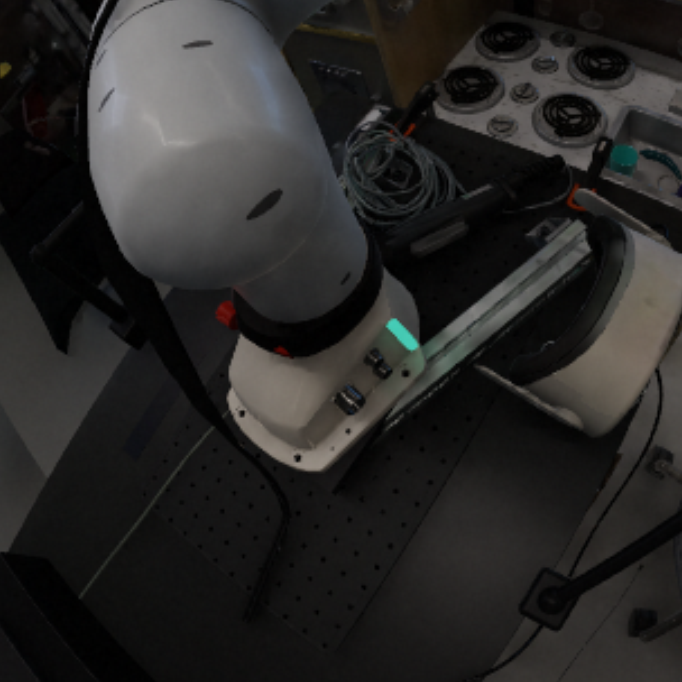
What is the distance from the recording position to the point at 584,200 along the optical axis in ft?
1.416

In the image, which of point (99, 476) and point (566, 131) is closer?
point (99, 476)

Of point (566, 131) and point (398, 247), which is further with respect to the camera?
point (566, 131)

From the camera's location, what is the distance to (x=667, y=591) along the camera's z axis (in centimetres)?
94.7

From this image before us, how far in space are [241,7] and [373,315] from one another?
270 millimetres

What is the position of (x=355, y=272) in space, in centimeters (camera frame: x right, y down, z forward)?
(1.1, -5.1, 40.6)

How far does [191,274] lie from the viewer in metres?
0.217

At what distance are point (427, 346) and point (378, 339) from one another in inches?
3.51

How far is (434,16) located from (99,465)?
0.905 meters

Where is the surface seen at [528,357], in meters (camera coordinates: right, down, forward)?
(0.146, 0.014, 0.406)

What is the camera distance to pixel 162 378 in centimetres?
68.4

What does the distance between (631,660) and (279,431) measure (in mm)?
1000

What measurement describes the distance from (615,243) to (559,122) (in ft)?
1.729

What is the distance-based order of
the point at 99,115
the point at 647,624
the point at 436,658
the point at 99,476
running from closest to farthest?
1. the point at 99,115
2. the point at 436,658
3. the point at 99,476
4. the point at 647,624

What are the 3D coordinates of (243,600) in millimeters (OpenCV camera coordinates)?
(-112, 283, 545)

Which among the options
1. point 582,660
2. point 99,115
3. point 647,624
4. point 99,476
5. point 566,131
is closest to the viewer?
point 99,115

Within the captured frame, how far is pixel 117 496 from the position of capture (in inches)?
25.18

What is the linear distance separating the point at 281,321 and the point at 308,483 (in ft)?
0.707

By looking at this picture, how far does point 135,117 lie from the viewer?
187 mm

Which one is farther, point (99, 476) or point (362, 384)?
point (99, 476)

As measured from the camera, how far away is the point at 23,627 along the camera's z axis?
51.2cm

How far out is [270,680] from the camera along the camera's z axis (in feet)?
1.649

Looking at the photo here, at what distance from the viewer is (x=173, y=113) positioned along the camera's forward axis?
0.182 meters
